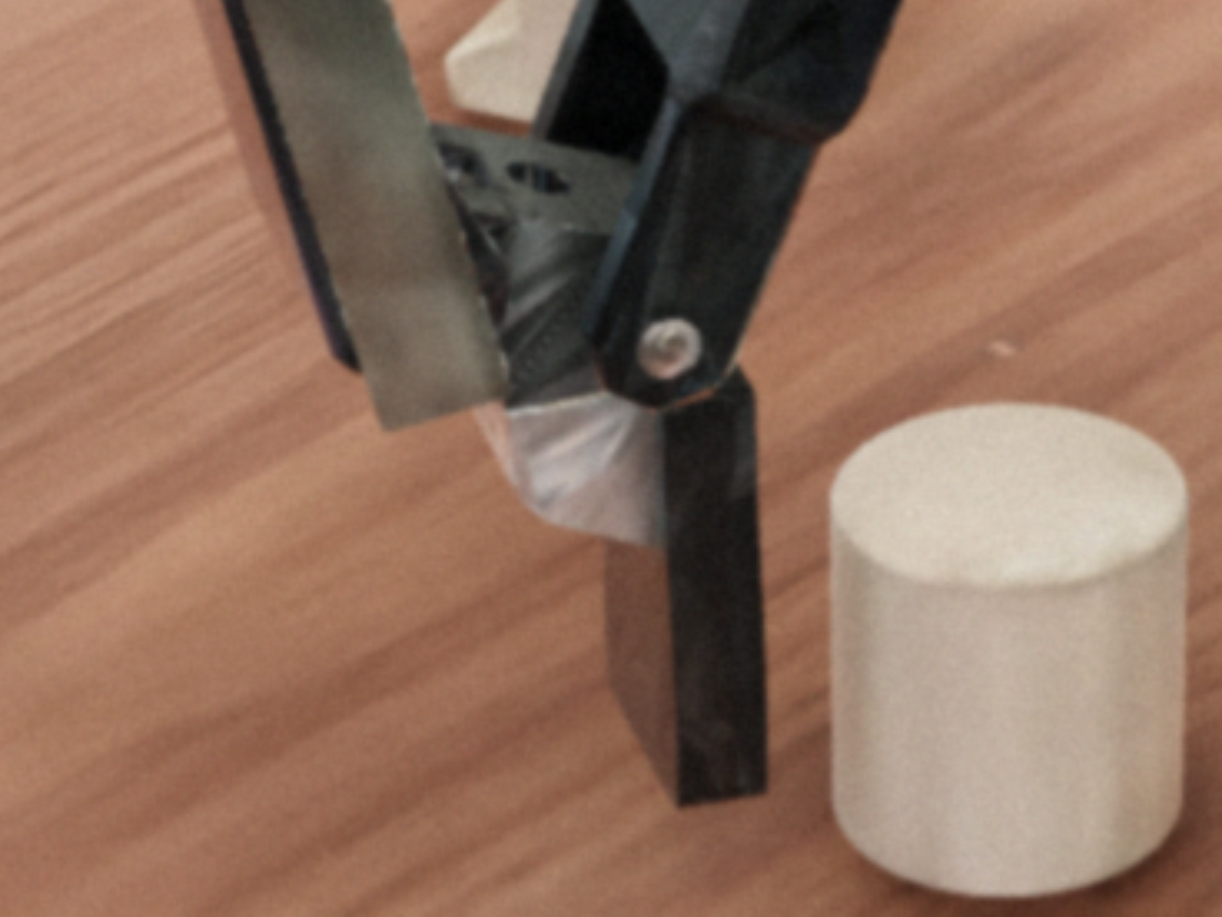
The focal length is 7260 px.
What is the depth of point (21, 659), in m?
0.616
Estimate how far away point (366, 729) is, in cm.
60.7
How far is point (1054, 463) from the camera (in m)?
0.586
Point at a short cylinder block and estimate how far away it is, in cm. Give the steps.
Pixel: (984, 603)
Edges: (1009, 405), (1009, 896)
Apparent size = 896 − 405 = 491 px
Actual size ≈ 4.0 cm
Distance from the camera = focal length × actual size ÷ apparent size = 7260 × 4.0 ÷ 491 = 59.1 cm
